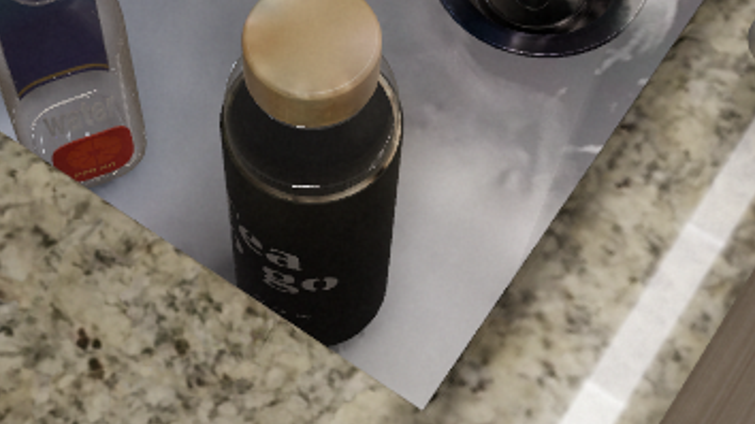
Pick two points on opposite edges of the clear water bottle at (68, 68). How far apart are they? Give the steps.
Physical size: about 6.1 cm
Edge pixels: (0, 91), (129, 48)
Size in pixels = sqrt((129 - 0)^2 + (91 - 48)^2) = 136 px
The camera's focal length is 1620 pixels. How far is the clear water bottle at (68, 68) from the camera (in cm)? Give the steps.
Distance = focal length * physical size / size in pixels = 1620 * 6.1 / 136 = 72.7 cm
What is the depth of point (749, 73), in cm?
62.5
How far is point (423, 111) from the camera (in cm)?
82.0
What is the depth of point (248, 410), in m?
0.574
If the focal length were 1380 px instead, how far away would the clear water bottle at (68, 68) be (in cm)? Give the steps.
Distance = focal length * physical size / size in pixels = 1380 * 6.1 / 136 = 61.9 cm
